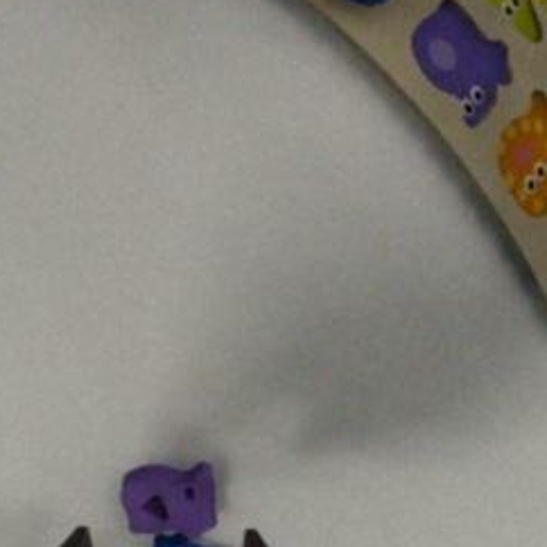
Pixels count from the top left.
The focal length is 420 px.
Q: What's the z-distance of pixel (403, 82) from the camera?
A: 11.2 cm
Q: Depth estimate for pixel (274, 509), please.
A: 15.0 cm
Q: What depth would a depth sensor at the camera report for pixel (333, 498)?
A: 15.4 cm
Q: Could you estimate how far pixel (371, 331) is from the camera?
A: 13.6 cm
Q: Where along the depth axis is pixel (240, 480), counting from the camera?
A: 14.2 cm
Q: Please tell me the depth of pixel (272, 317) as seen from the camera.
A: 12.8 cm
